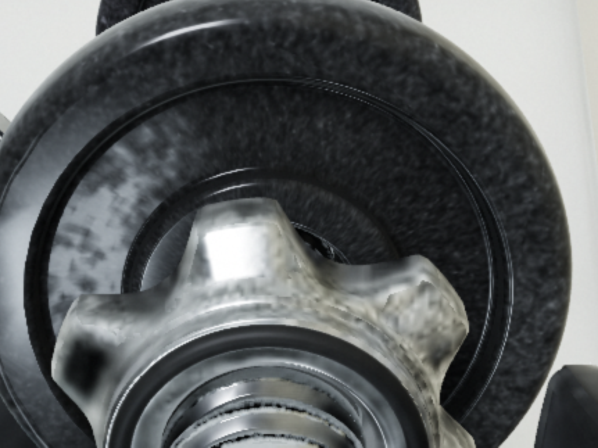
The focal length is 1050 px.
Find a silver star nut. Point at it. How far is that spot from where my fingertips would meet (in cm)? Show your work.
Where the fingertips would meet: at (254, 437), depth ≈ 12.3 cm
Silver star nut: at (114, 341), depth ≈ 12.3 cm
Forward = object depth − fingertip depth = 12.3 − 12.3 = 0.0 cm
Right of the fingertips ≈ -1.6 cm
Down from the fingertips ≈ -1.1 cm
Distance = √(forward² + right² + down²) = √(0.0² + (-1.6)² + (-1.1)²) = 1.9 cm
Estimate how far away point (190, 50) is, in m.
0.143
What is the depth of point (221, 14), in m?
0.142
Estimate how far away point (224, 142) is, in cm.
15.1
